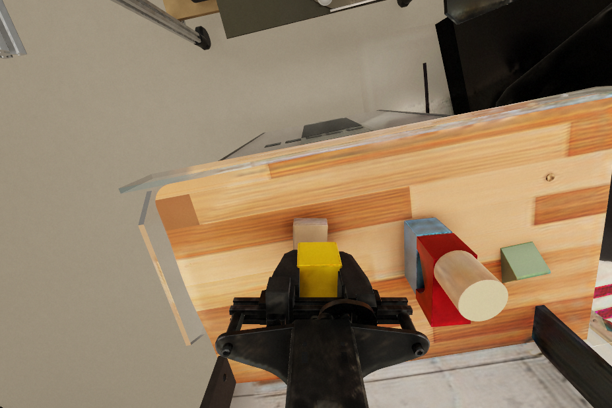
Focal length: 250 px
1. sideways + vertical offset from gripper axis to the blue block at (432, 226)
97 mm to the right; 15 mm up.
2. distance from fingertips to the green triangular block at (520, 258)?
192 mm.
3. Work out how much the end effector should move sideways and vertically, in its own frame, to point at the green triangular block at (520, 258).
186 mm to the right; 21 mm down.
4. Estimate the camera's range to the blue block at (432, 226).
210 mm.
